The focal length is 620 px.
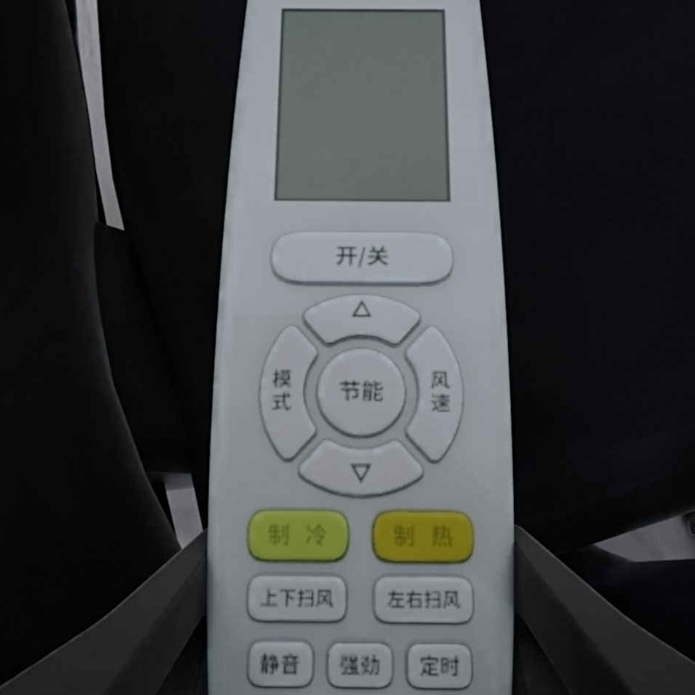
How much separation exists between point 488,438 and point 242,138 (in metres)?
0.070

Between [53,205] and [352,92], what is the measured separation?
0.216m

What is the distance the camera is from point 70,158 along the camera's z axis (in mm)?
316

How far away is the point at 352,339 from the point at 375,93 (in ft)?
0.158

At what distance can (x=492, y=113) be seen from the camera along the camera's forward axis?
1.189ft

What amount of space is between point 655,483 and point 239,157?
304 millimetres

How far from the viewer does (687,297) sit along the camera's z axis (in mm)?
343

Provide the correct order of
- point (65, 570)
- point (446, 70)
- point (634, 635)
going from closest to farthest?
point (634, 635) < point (446, 70) < point (65, 570)

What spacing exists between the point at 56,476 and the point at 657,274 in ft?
1.031

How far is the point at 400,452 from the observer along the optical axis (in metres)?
0.102

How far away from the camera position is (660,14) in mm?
379

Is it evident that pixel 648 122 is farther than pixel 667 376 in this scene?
Yes

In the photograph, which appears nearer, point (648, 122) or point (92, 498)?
point (92, 498)

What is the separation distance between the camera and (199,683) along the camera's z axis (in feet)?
0.321

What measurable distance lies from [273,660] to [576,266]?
0.301 m

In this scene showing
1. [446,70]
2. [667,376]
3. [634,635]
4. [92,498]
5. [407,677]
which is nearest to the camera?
[634,635]

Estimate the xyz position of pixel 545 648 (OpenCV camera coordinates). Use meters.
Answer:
(0.027, 0.041, 0.085)

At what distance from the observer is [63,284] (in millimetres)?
275

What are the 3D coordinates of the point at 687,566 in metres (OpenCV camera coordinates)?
(0.155, 0.100, 0.282)

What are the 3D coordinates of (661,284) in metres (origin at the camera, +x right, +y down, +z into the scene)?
(0.174, -0.035, 0.344)

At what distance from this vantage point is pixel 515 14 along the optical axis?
37.3 centimetres

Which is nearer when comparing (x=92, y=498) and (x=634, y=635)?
(x=634, y=635)

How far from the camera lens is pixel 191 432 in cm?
34.1
